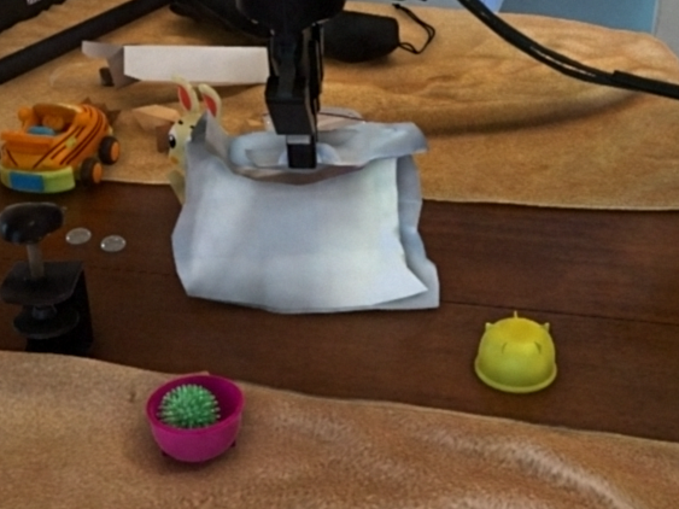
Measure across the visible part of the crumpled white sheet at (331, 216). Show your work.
True size: about 18.6 cm
Edge pixels: (183, 206), (418, 222)
Size in pixels = sqrt((418 - 183)^2 + (222 - 206)^2) = 236 px
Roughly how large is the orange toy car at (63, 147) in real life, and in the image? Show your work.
True size: about 11.0 cm
Edge pixels: (1, 147), (119, 147)
Size in pixels = 119 - 1 = 118 px
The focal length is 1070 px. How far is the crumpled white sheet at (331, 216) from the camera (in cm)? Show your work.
Depth = focal length * true size / size in pixels = 1070 * 18.6 / 236 = 84.3 cm
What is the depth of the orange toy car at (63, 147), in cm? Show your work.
Depth = focal length * true size / size in pixels = 1070 * 11.0 / 118 = 99.7 cm
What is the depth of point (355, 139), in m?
0.84
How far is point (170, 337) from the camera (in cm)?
80.6
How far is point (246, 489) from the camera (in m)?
0.65
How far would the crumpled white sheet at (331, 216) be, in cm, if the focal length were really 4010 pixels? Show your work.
Depth = focal length * true size / size in pixels = 4010 * 18.6 / 236 = 316.0 cm
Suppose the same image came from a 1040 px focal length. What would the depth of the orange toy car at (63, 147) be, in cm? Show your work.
Depth = focal length * true size / size in pixels = 1040 * 11.0 / 118 = 96.9 cm
